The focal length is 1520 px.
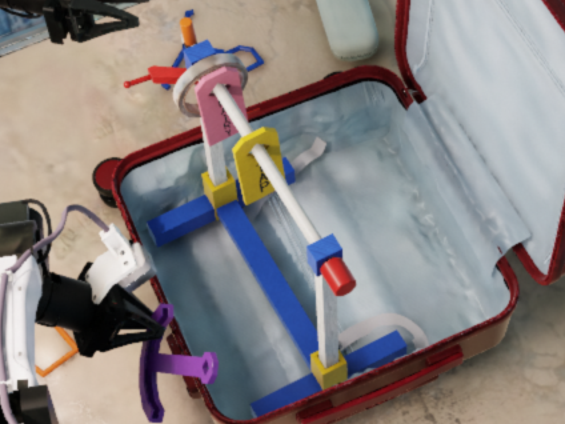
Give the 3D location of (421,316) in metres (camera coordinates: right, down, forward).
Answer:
(0.181, 0.136, 1.980)

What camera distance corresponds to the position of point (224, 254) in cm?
204.2

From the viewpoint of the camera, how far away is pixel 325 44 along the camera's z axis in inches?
87.54

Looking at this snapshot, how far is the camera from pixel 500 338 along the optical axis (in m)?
1.92

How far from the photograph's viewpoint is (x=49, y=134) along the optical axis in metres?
2.16

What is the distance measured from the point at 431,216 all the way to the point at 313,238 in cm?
44.5

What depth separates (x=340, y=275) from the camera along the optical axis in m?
1.61

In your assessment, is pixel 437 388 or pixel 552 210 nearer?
pixel 552 210

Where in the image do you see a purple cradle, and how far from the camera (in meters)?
(149,400), 1.772 meters

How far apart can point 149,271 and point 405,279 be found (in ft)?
1.47

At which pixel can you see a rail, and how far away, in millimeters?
(309, 228), 1646 millimeters

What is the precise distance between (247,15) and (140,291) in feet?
1.57

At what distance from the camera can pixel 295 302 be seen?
1949 millimetres

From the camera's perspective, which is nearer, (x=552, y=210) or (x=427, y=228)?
(x=552, y=210)

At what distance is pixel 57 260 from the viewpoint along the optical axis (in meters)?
2.06

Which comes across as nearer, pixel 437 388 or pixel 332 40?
pixel 437 388

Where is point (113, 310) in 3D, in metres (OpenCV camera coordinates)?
(-0.188, 0.109, 1.697)

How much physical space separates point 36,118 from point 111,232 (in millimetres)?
532

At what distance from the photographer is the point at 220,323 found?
1.99 m
